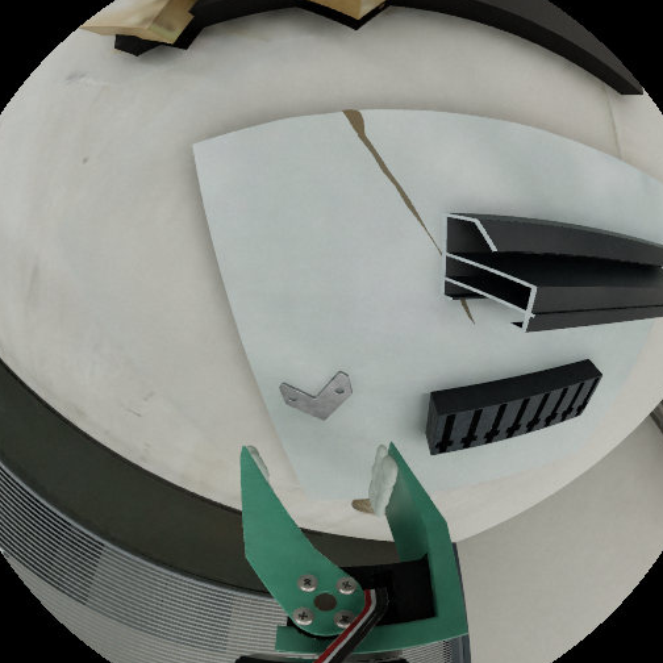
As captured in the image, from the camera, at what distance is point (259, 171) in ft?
0.27

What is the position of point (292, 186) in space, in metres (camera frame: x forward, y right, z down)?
(0.084, -0.013, -0.050)

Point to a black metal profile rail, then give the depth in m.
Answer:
(600,282), 0.070 m

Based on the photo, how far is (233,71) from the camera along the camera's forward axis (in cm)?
6.8

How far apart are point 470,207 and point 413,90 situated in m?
0.05

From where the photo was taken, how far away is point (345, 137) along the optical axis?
2.92 inches

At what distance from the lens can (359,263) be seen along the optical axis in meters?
0.10

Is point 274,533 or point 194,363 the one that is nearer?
point 274,533

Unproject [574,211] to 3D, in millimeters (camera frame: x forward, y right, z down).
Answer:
(78, 106, -53)

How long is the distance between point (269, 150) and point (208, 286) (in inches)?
2.78

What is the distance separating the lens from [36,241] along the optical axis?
100 millimetres

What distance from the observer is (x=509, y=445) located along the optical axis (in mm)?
167

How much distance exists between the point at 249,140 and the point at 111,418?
26.8cm

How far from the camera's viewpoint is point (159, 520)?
0.21m

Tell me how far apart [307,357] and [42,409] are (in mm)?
369

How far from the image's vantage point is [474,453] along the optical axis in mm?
170

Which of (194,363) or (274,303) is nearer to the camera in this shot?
(274,303)

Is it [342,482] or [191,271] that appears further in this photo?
[342,482]

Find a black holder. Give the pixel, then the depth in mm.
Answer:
(503, 416), 121 mm
